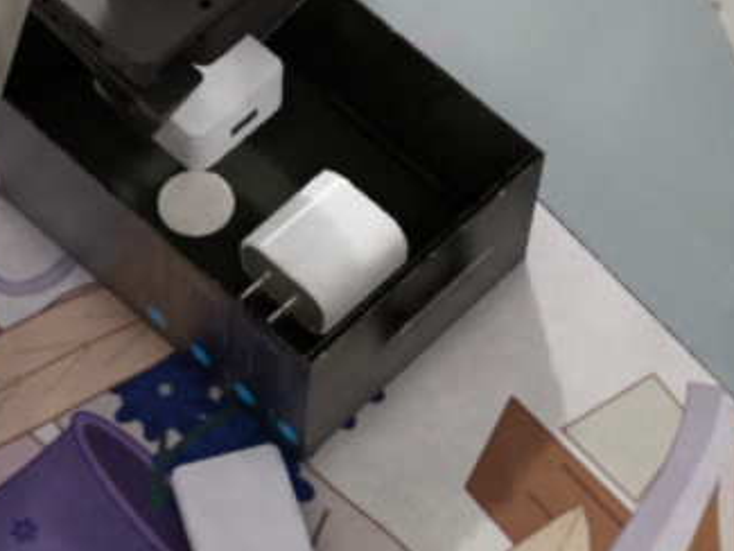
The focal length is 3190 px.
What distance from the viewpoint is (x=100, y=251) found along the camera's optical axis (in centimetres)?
110.6

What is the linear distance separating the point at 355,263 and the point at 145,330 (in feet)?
0.259

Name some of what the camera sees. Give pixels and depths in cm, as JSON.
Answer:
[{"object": "white charger plug", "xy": [299, 258], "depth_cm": 110.2}]

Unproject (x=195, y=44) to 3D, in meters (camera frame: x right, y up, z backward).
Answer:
(-0.055, 0.074, -1.021)

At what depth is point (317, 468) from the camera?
1.097 meters

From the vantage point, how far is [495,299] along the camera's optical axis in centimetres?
113.3

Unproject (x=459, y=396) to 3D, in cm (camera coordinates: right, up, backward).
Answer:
(3.2, -4.2, -111.4)

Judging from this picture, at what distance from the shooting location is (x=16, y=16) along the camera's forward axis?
781 mm

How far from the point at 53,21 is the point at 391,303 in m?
0.144

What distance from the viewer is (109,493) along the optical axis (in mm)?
1089

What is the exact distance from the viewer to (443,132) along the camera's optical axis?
44.10 inches

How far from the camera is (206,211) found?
1.142 m

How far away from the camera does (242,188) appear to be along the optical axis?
45.18 inches

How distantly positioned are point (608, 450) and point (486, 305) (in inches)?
2.75

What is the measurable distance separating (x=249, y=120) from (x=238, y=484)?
0.126m
